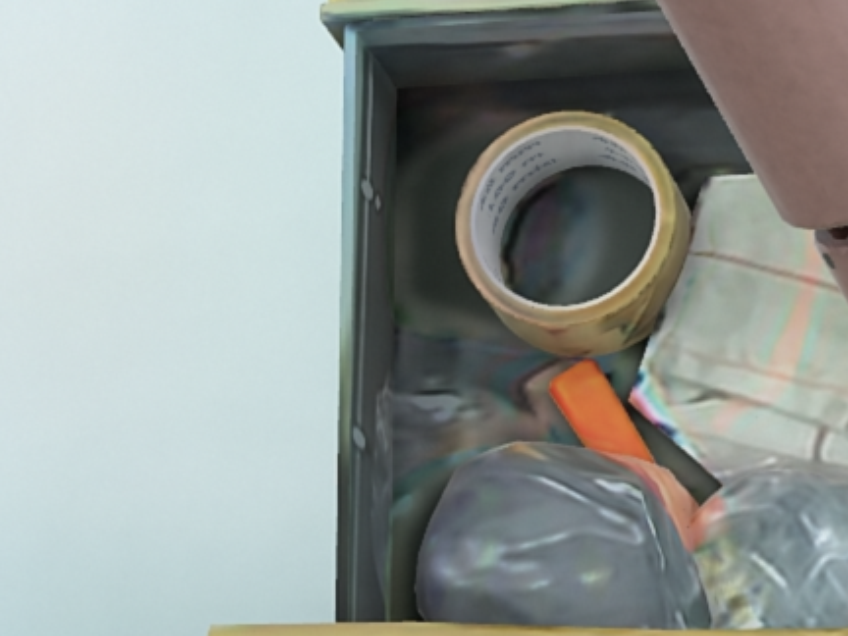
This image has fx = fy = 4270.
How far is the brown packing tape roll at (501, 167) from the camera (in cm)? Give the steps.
True size ≈ 9.1 cm
Edges: (486, 301), (666, 166)
Size in pixels = √((666 − 486)² + (301 − 166)²) = 225 px
Depth = focal length × true size / size in pixels = 4270 × 9.1 / 225 = 172.7 cm
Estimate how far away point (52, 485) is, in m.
2.325
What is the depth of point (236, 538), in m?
2.295
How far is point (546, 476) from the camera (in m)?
1.717
